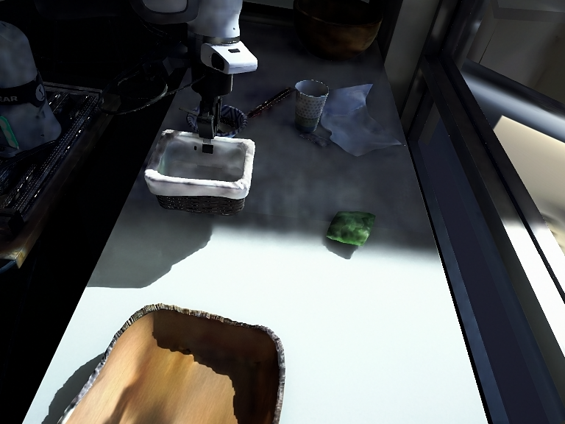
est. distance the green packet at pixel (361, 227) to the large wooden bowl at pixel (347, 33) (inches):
30.4
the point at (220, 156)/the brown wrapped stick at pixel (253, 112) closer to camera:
point at (220, 156)
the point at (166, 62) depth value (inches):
27.4
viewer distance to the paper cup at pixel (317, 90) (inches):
43.7
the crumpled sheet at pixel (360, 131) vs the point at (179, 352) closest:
point at (179, 352)
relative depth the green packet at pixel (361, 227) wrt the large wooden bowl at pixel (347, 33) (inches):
-19.2
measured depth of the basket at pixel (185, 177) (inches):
33.0
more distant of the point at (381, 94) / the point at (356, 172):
point at (381, 94)
